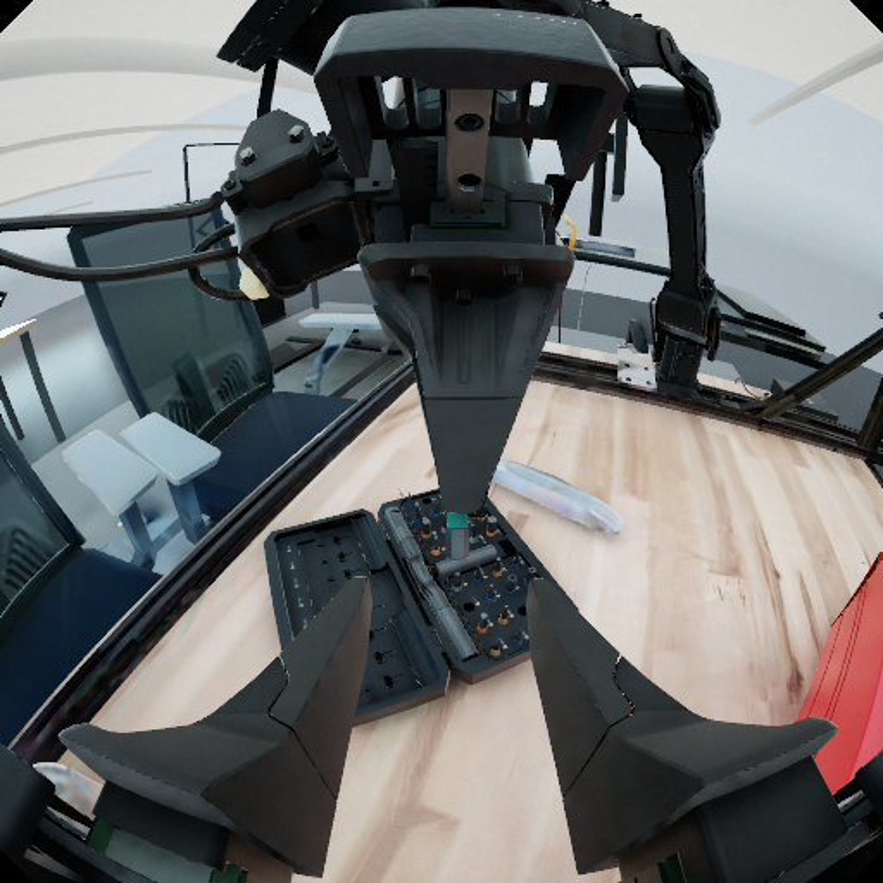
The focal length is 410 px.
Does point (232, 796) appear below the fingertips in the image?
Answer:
yes
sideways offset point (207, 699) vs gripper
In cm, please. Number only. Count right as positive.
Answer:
-14.7
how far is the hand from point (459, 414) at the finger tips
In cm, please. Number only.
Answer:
5.0
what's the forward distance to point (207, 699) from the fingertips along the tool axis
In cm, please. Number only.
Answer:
3.9
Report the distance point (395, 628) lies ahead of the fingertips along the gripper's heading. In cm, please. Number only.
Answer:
9.6
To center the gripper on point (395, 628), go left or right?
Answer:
left
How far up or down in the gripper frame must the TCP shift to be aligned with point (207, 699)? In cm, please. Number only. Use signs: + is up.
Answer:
-14.4
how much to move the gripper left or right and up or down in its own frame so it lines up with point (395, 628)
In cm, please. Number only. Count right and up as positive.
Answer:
-3.0, -11.8
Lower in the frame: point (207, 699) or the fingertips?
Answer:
point (207, 699)
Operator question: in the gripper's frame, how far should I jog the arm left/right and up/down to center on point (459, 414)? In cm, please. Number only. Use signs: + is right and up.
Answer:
0.3, 4.1
